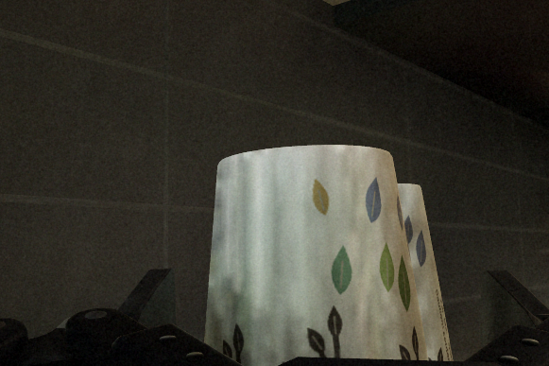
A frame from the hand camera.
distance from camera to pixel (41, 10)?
420 millimetres
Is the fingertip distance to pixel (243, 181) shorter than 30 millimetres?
no
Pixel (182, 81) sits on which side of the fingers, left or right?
left
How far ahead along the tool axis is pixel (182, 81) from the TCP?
340 millimetres
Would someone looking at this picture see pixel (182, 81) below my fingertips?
no
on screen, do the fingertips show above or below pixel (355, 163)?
below
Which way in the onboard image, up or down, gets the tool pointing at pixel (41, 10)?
up
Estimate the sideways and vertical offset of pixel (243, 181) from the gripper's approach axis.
25 millimetres left and 31 millimetres up
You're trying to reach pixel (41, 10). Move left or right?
left
